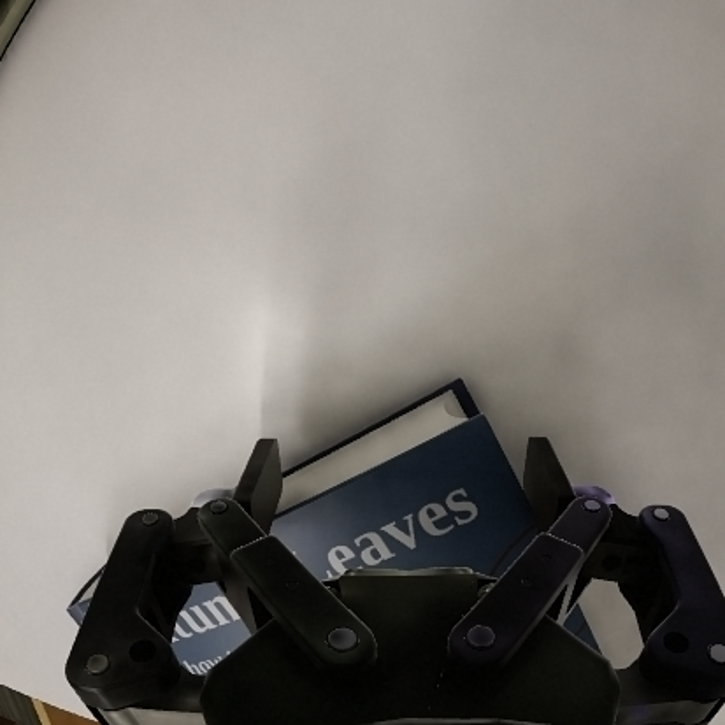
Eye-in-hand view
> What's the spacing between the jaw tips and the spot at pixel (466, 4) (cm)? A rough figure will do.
The gap between the jaw tips and the spot at pixel (466, 4) is about 18cm.
